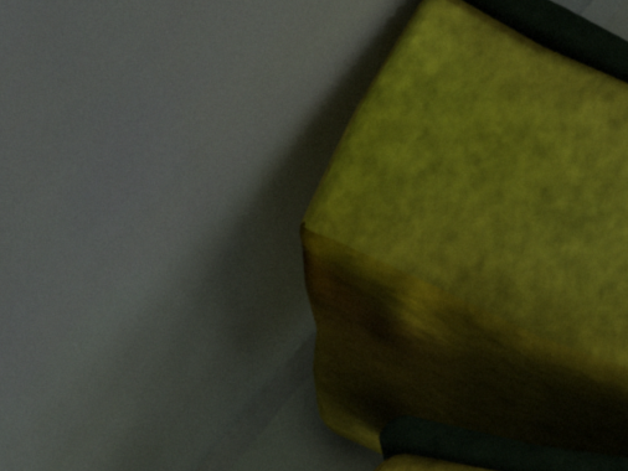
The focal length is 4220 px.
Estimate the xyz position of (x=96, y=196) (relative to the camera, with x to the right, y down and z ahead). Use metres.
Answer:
(-0.027, -0.005, 0.521)

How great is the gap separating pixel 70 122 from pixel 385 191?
8.3 cm

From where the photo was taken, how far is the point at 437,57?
0.575 metres

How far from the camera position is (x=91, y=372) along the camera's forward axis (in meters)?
0.570

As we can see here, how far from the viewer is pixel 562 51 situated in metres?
0.577

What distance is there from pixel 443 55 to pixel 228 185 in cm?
3.5

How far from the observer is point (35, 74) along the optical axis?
18.65 inches

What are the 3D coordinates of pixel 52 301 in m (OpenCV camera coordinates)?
(-0.033, 0.008, 0.534)

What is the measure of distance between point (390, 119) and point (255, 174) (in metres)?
0.020

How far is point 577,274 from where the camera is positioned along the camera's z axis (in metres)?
0.564

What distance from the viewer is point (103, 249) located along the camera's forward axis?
53.8 centimetres

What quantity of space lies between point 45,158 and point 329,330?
115 millimetres

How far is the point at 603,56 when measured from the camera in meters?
0.574

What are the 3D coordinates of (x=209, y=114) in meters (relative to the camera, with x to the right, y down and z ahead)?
(-0.013, -0.015, 0.539)

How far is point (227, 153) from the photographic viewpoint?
1.829 ft

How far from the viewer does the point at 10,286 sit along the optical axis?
0.516 metres
